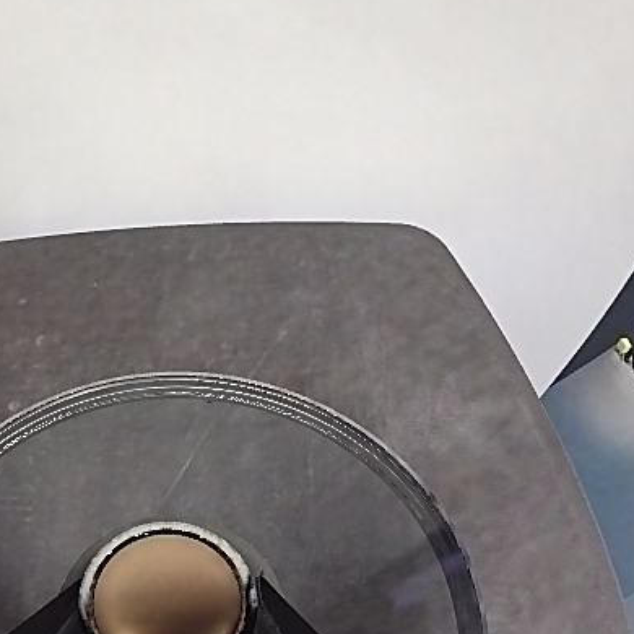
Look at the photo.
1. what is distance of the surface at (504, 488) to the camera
41.1 centimeters
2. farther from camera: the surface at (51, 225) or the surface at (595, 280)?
The surface at (595, 280)
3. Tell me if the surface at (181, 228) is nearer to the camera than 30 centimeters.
No
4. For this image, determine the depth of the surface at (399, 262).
62.4 centimeters
